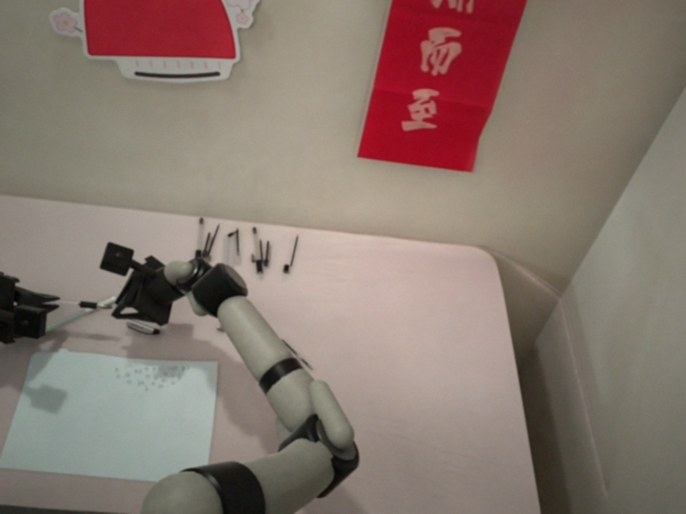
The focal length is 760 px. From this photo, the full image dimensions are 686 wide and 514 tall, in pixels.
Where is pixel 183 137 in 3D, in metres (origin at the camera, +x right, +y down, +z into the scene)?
(-0.286, -0.215, 1.369)

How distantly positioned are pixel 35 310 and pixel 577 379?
3.503 ft

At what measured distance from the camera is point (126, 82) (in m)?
1.279

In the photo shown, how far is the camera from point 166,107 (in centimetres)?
131.8

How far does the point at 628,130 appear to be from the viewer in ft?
4.428

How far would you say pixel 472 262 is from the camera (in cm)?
155.0

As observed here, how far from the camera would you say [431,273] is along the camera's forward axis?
1.512 m

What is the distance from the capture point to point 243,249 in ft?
4.840

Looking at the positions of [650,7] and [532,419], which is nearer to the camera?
[650,7]

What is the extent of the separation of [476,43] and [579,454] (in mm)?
853

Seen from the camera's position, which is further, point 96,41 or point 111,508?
point 96,41

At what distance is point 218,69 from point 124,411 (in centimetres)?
57.4

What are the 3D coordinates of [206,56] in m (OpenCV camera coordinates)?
(-0.221, -0.325, 1.236)

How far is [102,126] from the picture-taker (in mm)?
1350

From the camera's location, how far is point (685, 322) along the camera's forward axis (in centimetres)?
120.9

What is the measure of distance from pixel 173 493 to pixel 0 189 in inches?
38.73

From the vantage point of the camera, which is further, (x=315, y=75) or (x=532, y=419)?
(x=532, y=419)
